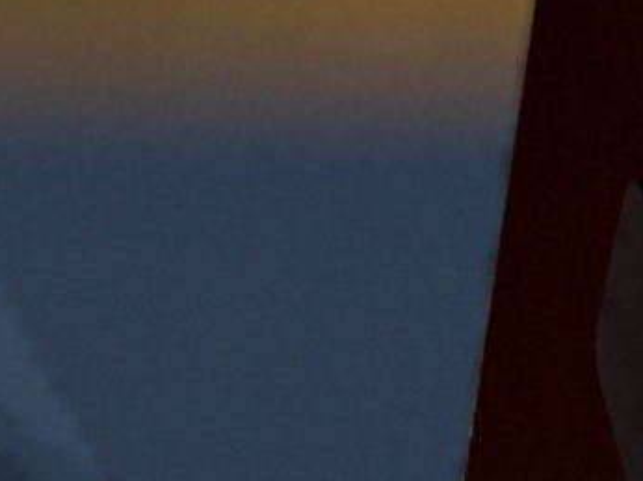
Find the distance between point (294, 296) and the camera. Report lengths in meters. Roughly is fine.
0.10 metres
depth of point (41, 416)
Report lengths in meters. Roughly is fine.
0.10 metres
Estimate the true distance between point (67, 21) and point (199, 80). Report lengths in meters. Roughly is fine.
0.01 metres
Has point (116, 188) got more than 0.22 metres of space between it and the camera?
Nope
What's the distance to point (199, 80) from the camera position, in meters? Roughly is fine.
0.08 metres
Estimate depth: point (495, 39). Report lengths in meters. Roughly is fine.
0.08 metres
What depth would a depth sensor at the camera report for point (67, 21), in meters? Roughly is fine.
0.08 metres
depth from camera for point (629, 190)
Report lengths in meters. Roughly is fine.
0.10 metres
